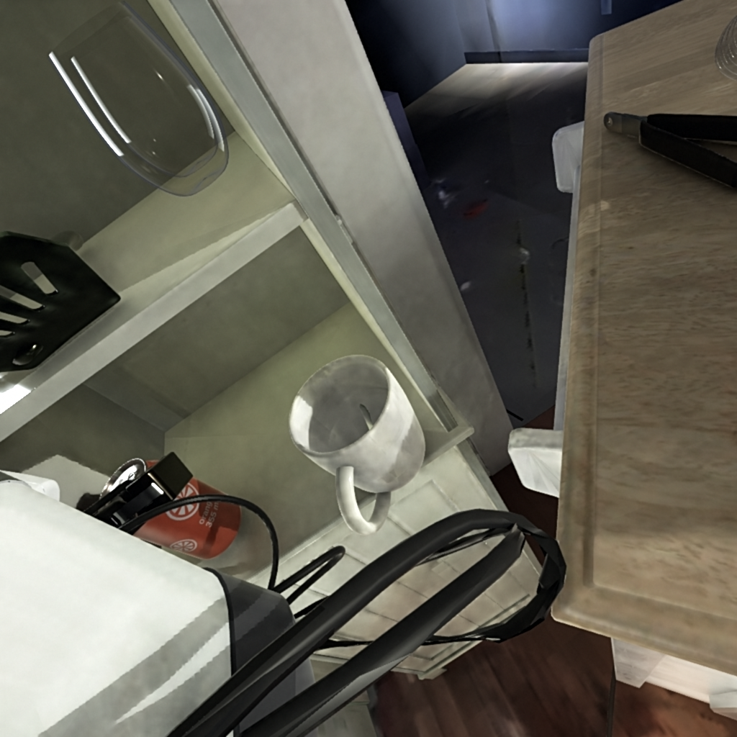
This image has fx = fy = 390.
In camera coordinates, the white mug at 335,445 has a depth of 36 cm.
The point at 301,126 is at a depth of 46 cm.
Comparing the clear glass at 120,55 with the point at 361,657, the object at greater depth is the clear glass at 120,55.
